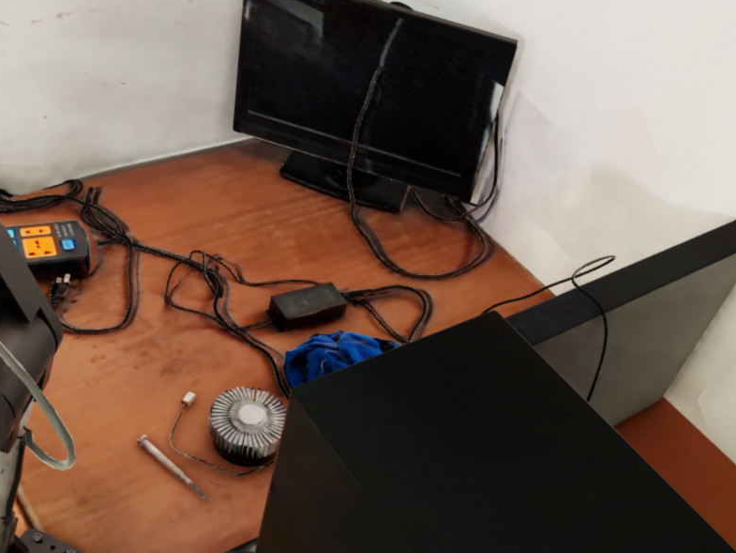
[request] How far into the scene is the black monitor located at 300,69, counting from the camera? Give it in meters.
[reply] 1.35 m.
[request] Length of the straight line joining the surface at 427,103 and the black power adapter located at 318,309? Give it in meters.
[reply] 0.36 m.
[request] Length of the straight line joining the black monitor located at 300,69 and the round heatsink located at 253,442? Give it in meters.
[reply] 0.61 m.
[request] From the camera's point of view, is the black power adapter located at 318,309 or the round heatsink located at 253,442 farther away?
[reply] The black power adapter.
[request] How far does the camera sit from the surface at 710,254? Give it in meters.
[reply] 1.02 m.
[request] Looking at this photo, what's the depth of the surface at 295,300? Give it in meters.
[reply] 1.21 m.
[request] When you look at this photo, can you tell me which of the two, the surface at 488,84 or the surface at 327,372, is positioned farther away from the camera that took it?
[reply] The surface at 488,84.
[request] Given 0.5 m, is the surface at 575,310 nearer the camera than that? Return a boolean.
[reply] False
